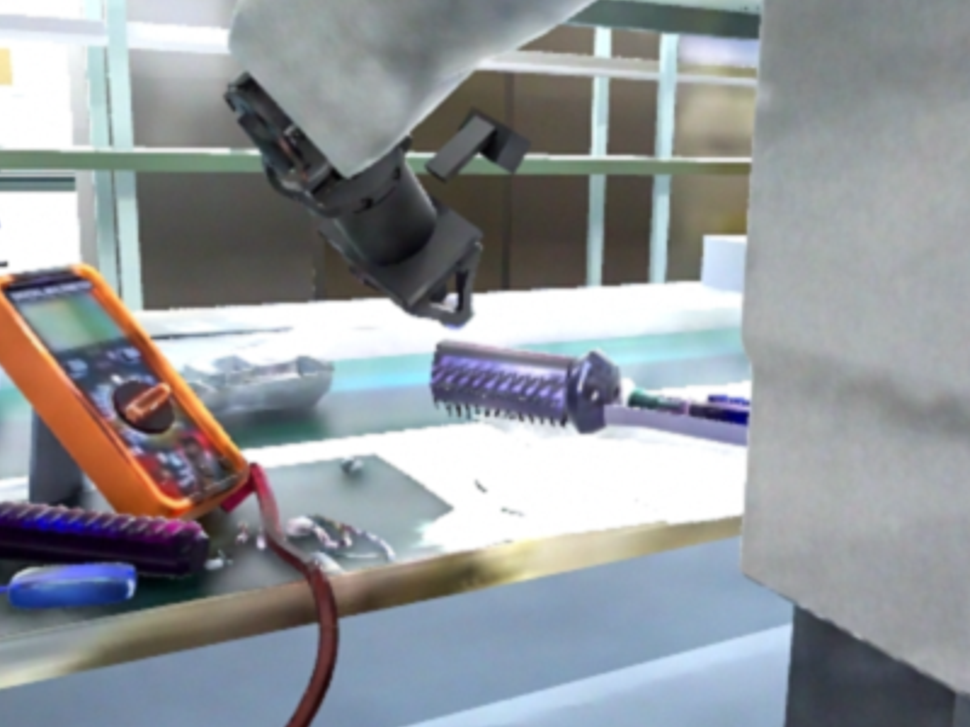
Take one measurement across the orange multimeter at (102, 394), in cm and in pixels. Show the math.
Real size ≈ 10.1 cm
Endpoints: (31, 450), (159, 350)
Size in pixels = sqrt((159 - 31)^2 + (450 - 350)^2) = 162 px
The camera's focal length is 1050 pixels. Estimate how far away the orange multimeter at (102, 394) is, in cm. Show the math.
Depth = focal length * real size / size in pixels = 1050 * 10.1 / 162 = 65.5 cm
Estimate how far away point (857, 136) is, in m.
0.45
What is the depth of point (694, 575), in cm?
245.7
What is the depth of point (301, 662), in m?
2.00
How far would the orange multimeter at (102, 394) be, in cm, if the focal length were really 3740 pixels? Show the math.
Depth = focal length * real size / size in pixels = 3740 * 10.1 / 162 = 233.2 cm
